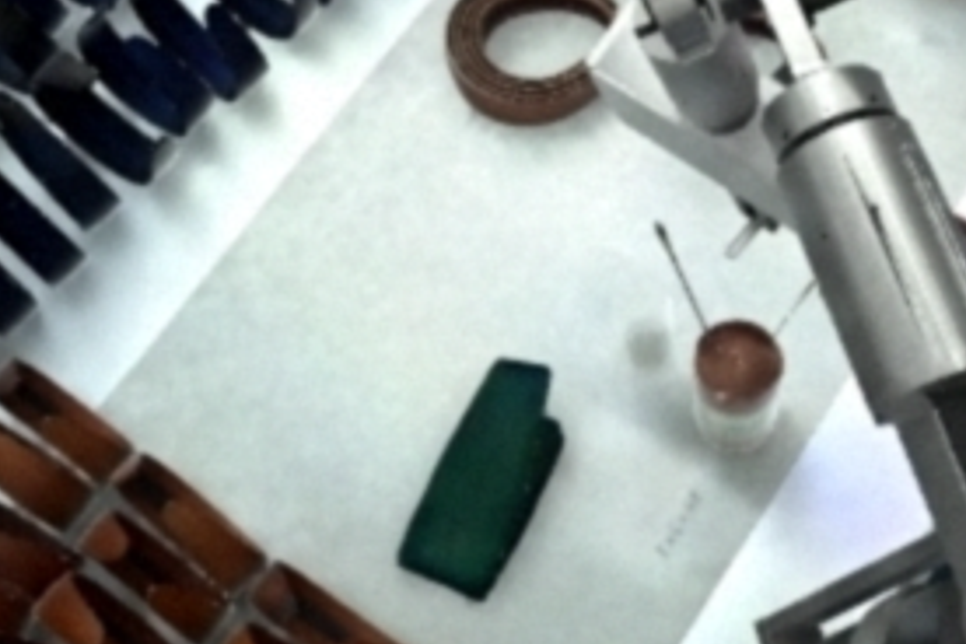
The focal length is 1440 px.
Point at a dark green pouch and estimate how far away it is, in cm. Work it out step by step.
Location: (453, 537)
Endpoints: (437, 584), (547, 364)
Apparent size = √((547 - 437)² + (584 - 364)²) = 246 px
Real size ≈ 18.5 cm
Distance = focal length × real size / apparent size = 1440 × 18.5 / 246 = 108.3 cm
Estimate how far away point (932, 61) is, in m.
1.247
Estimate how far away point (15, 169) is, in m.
1.303
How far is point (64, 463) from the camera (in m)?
1.170
